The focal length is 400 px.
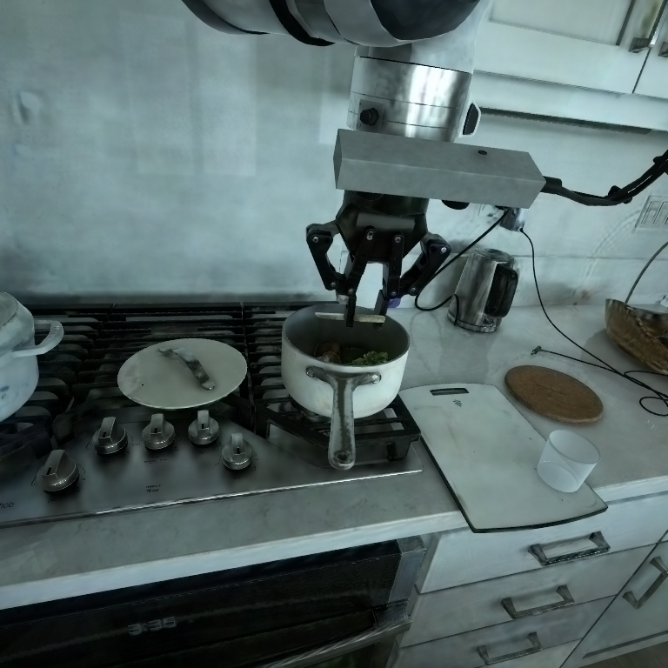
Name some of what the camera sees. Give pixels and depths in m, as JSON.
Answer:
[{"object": "basket", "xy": [624, 320], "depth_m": 0.988}, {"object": "electric kettle", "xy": [491, 284], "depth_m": 0.976}, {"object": "white cutting board", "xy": [509, 494], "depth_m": 0.567}, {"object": "hob grate", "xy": [64, 434], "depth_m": 0.566}]

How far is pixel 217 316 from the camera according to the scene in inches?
37.41

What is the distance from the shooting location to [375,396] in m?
0.58

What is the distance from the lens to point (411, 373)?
32.69 inches

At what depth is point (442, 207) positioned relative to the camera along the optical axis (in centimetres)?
102.4

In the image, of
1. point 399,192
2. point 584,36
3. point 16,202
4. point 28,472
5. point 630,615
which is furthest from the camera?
point 630,615

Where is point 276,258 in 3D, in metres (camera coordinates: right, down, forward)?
(-0.139, -0.181, 0.962)

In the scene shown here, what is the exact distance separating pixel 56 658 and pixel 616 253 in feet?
5.14

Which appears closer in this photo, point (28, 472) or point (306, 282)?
point (28, 472)

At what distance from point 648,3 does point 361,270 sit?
66.0cm

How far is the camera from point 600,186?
1105mm

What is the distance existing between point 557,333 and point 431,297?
34.5 centimetres

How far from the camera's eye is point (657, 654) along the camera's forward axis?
1270 mm

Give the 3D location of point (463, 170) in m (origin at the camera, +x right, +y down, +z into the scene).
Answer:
(0.079, -0.101, 0.246)

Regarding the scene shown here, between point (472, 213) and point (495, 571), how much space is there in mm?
816

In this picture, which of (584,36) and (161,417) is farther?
(584,36)

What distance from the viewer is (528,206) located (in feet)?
0.88

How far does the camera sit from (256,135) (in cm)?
82.3
